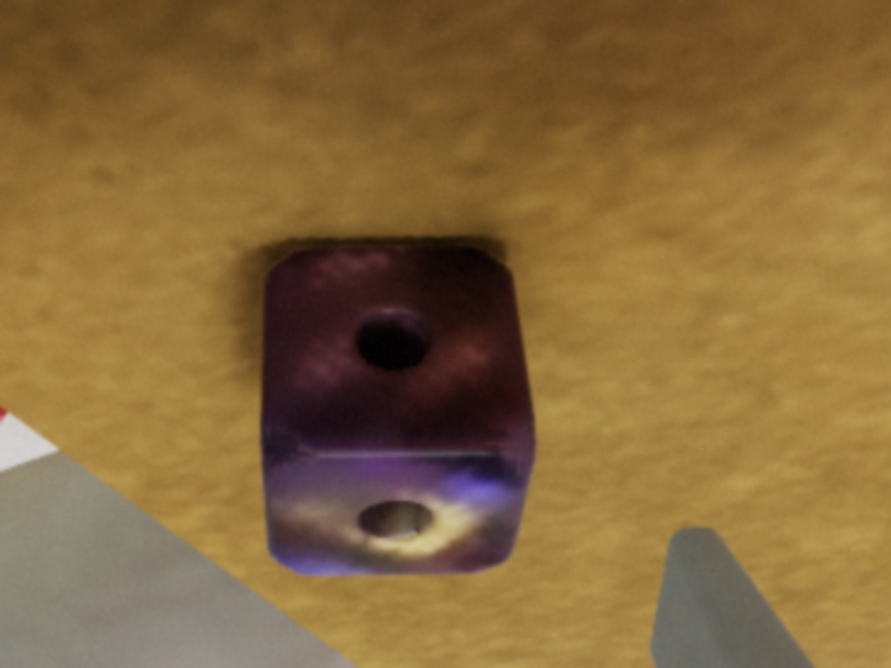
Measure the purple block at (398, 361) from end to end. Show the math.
Actual size ~ 4.7 cm
Endpoints: (398, 246), (398, 574)
Apparent size = 574 - 246 = 328 px
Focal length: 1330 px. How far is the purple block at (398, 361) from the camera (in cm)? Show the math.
Depth = focal length * actual size / apparent size = 1330 * 4.7 / 328 = 19.1 cm
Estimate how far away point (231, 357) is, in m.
0.213
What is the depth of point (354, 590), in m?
0.275
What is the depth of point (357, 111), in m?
0.172
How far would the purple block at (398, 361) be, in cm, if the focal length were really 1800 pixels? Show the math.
Depth = focal length * actual size / apparent size = 1800 * 4.7 / 328 = 25.8 cm
